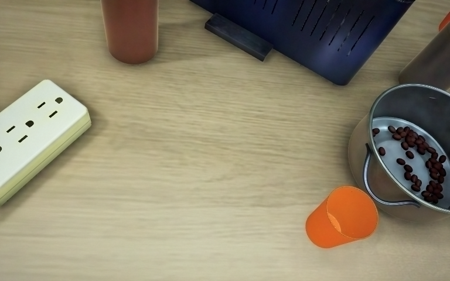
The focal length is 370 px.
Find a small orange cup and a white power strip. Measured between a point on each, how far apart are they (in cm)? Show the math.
Small orange cup: pixel (348, 205), depth ~ 29.6 cm
White power strip: pixel (58, 116), depth ~ 29.0 cm
Difference in the image plane ~ 24.2 cm
Depth difference = 29.6 - 29.0 = 0.6 cm
Total distance = sqrt(difference in the image plane**2 + depth difference**2) = sqrt(24.2**2 + 0.6**2) = 24.2 cm
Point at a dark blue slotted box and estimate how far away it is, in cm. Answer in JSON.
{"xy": [309, 37], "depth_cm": 35.9}
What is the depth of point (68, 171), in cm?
29.7
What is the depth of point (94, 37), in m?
0.362
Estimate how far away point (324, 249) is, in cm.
30.4
